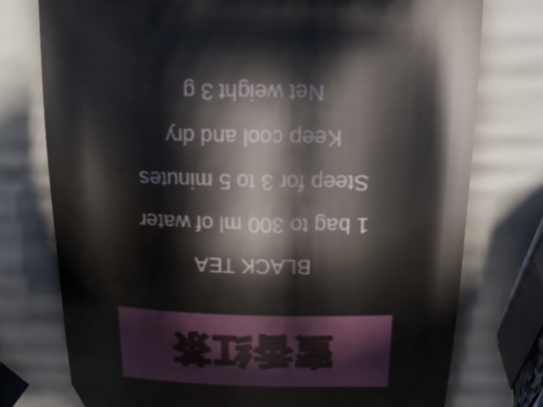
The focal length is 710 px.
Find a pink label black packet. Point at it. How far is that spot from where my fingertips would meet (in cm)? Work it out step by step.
Where the fingertips would meet: pixel (252, 186), depth ≈ 13.3 cm
Pink label black packet: pixel (251, 206), depth ≈ 13.1 cm
Ahead = object depth - fingertip depth = 13.1 - 13.3 = -0.2 cm
Right of the fingertips ≈ 0.0 cm
Down from the fingertips ≈ 0.4 cm
Total distance = √(ahead² + right² + down²) = √((-0.2)² + 0.0² + 0.4²) = 0.4 cm
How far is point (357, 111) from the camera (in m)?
0.127
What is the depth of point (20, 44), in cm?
13.3
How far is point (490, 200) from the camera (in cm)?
13.5
